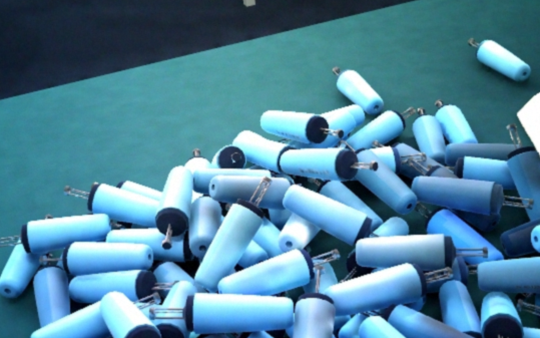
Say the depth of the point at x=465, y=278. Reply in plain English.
The point at x=465, y=278 sits about 871 mm away.
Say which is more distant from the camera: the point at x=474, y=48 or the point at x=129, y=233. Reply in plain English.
the point at x=474, y=48
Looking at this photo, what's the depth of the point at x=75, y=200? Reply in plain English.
Its depth is about 1091 mm.
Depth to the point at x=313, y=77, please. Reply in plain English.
About 1338 mm.
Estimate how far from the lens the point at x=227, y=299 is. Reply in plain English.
It's roughly 760 mm from the lens.
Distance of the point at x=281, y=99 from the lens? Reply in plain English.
It's about 1283 mm away.
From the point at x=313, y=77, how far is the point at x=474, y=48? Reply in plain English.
It comes to 265 mm.
